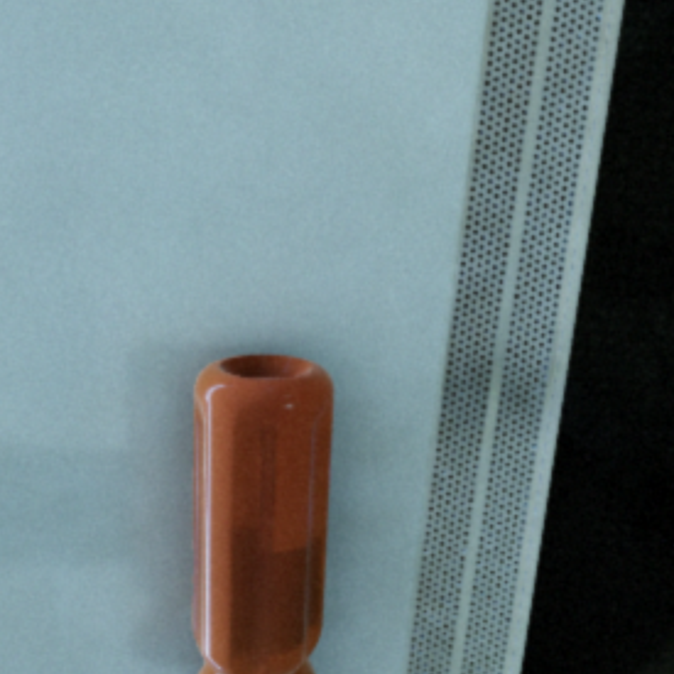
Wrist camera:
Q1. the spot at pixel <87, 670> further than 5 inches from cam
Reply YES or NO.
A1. YES

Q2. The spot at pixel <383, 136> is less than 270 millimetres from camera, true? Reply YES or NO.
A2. YES

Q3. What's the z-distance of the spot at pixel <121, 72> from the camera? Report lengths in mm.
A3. 122 millimetres

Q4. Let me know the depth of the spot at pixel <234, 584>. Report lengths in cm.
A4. 11.7 centimetres

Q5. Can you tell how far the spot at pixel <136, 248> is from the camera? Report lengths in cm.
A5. 13.1 centimetres

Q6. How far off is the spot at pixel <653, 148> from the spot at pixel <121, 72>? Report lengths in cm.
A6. 95.8 centimetres

